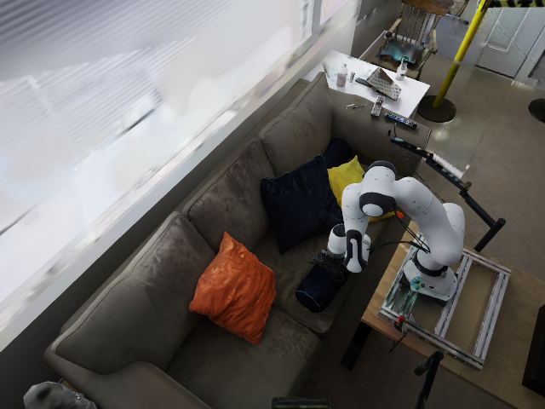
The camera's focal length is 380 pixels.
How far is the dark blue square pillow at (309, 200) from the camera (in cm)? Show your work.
Real size ≈ 38.5 cm
Edges: (267, 215), (333, 193)
Apparent size = √((333 - 267)² + (215 - 193)²) = 70 px
Distance = focal length · real size / apparent size = 380 · 38.5 / 70 = 209.0 cm
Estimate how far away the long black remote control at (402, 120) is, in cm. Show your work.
Real size ≈ 21.1 cm
Edges: (385, 113), (417, 127)
Apparent size = √((417 - 385)² + (127 - 113)²) = 35 px
Distance = focal length · real size / apparent size = 380 · 21.1 / 35 = 229.1 cm
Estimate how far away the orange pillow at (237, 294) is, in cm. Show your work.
Real size ≈ 36.0 cm
Edges: (221, 326), (257, 257)
Apparent size = √((257 - 221)² + (326 - 257)²) = 78 px
Distance = focal length · real size / apparent size = 380 · 36.0 / 78 = 175.4 cm
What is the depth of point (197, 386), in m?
1.708
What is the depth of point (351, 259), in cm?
155.7
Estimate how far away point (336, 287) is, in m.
1.870
